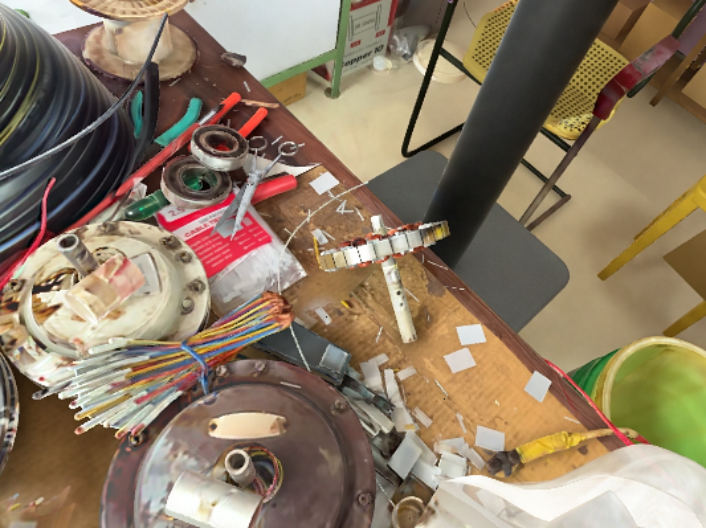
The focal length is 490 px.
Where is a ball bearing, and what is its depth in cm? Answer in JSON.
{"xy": [199, 138], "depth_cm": 55.4}
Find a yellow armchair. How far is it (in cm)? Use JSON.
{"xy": [590, 80], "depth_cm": 134.5}
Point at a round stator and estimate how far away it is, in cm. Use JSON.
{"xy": [382, 246], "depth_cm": 42.9}
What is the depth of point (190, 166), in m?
0.535
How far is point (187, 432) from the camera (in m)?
0.368
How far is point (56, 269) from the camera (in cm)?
40.3
